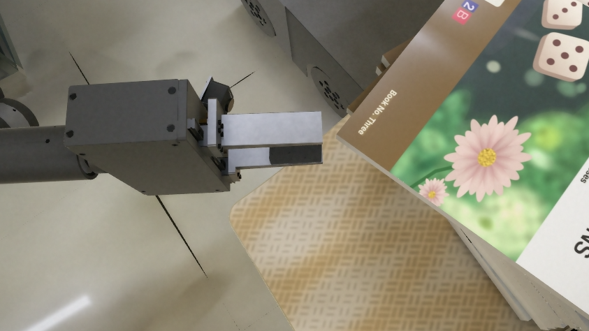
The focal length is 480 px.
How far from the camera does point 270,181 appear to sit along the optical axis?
58.2cm

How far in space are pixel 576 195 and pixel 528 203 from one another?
0.04 metres

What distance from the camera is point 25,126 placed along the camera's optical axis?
0.46 meters

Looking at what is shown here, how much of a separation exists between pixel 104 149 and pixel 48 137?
0.09 m

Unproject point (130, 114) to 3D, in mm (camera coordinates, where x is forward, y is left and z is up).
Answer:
(317, 109, 34)

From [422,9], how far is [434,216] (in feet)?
2.27

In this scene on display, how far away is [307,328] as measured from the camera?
21.07 inches

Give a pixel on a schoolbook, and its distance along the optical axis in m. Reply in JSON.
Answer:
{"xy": [515, 282], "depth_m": 0.485}

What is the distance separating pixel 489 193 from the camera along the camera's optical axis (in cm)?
36.5

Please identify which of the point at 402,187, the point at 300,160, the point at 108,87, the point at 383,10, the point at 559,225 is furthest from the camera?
the point at 383,10

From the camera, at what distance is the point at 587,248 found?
350 mm

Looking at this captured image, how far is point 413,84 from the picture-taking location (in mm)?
391

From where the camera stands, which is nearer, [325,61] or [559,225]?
[559,225]

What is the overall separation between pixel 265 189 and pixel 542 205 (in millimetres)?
310

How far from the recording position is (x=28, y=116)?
469 mm

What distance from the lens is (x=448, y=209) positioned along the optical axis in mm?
363

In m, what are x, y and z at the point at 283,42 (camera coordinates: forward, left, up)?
(1.332, 0.031, 0.339)

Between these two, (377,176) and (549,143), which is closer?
(549,143)
